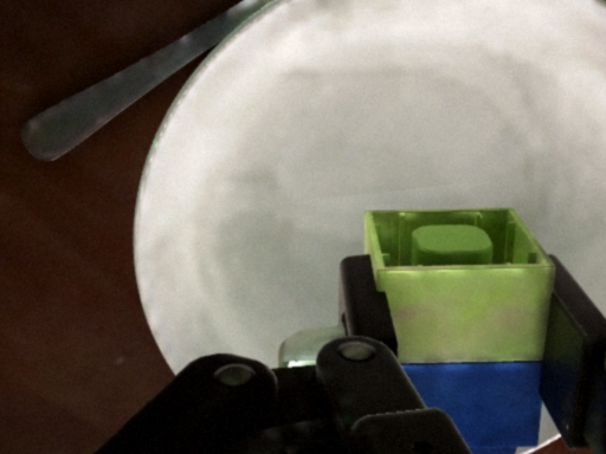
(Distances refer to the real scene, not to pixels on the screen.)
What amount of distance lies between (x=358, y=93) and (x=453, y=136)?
0.03 meters

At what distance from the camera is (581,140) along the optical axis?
0.21 metres

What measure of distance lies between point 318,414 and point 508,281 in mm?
47

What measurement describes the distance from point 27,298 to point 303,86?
0.401ft

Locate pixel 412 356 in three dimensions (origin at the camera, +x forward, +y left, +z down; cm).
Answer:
(15.2, -2.0, 2.4)

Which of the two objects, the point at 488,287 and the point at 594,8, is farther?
the point at 594,8

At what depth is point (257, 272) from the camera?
0.743 ft

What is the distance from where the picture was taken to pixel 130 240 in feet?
0.86

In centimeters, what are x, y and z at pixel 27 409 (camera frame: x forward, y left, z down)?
(28.3, 9.4, 6.2)

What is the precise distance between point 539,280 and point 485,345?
0.051ft

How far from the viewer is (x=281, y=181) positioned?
22.0 centimetres

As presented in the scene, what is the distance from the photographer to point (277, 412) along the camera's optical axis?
0.395ft

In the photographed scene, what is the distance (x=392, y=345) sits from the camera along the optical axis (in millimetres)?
131

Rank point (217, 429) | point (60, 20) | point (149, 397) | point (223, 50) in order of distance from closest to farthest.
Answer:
point (217, 429) < point (223, 50) < point (60, 20) < point (149, 397)

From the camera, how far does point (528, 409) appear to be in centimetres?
15.6

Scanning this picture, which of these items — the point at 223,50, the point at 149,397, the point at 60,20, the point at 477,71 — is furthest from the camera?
the point at 149,397

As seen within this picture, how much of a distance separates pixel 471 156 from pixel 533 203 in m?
0.02

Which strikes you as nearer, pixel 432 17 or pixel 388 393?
pixel 388 393

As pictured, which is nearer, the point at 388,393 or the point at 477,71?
the point at 388,393

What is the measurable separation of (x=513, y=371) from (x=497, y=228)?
3.5 centimetres

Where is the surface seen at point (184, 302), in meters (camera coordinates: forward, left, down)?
(0.204, 0.029, 0.019)

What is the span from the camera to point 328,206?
22.4cm

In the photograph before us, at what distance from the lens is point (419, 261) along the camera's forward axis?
0.516ft
